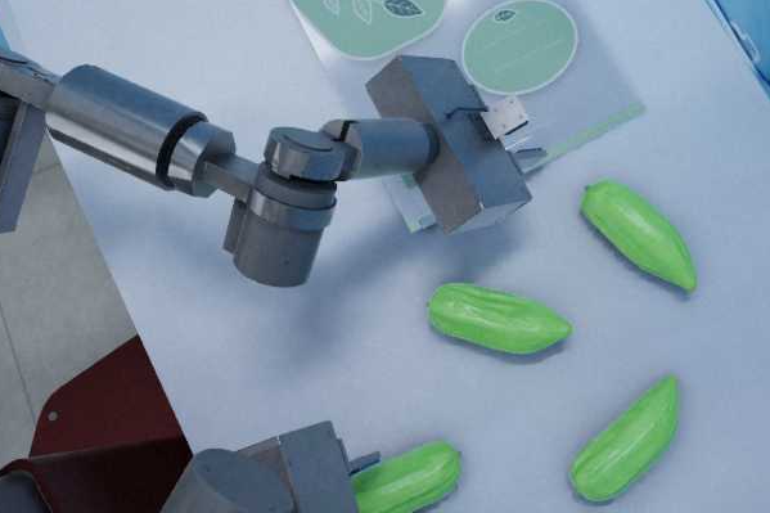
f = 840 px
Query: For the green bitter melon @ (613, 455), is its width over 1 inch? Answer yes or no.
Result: Yes
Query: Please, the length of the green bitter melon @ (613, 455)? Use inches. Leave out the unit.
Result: 4.8
